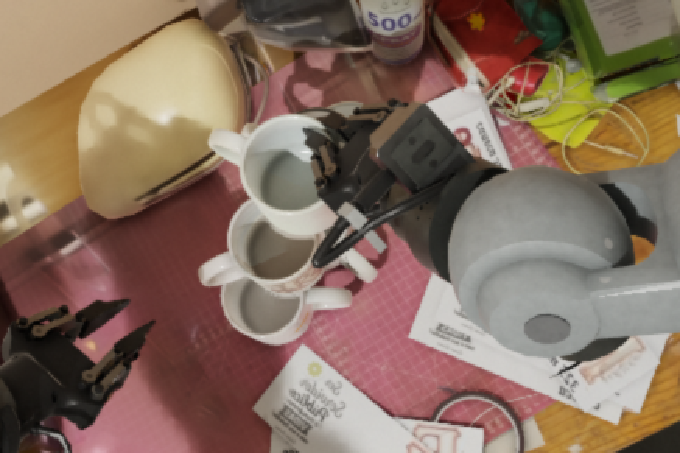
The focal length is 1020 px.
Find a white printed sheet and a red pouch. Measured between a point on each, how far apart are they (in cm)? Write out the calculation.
White printed sheet: pixel (441, 441), depth ~ 101.0 cm
Red pouch: pixel (466, 31), depth ~ 108.7 cm
Difference in the image plane ~ 41.8 cm
Depth difference = 108.7 - 101.0 = 7.7 cm
Straight-line distance = sqrt(difference in the image plane**2 + depth difference**2) = sqrt(41.8**2 + 7.7**2) = 42.5 cm
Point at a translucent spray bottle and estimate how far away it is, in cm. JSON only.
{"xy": [389, 21], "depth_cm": 99.9}
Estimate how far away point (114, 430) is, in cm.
109.1
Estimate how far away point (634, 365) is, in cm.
99.1
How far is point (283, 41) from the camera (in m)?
1.11
